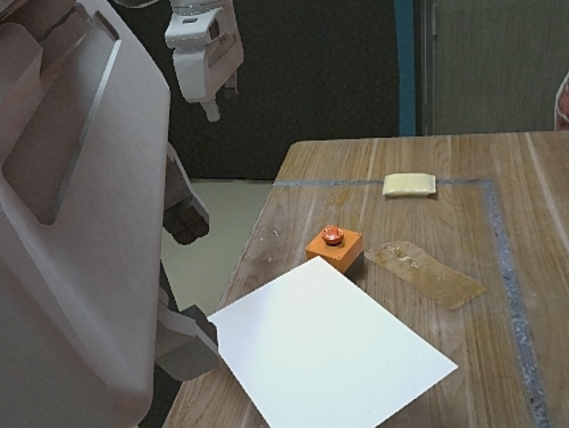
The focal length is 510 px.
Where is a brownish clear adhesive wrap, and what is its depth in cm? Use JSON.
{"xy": [410, 256], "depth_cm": 88.3}
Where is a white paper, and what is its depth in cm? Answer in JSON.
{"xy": [320, 394], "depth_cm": 59.0}
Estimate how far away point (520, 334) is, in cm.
71.2
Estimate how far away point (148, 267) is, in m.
0.14
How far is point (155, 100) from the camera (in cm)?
22.3
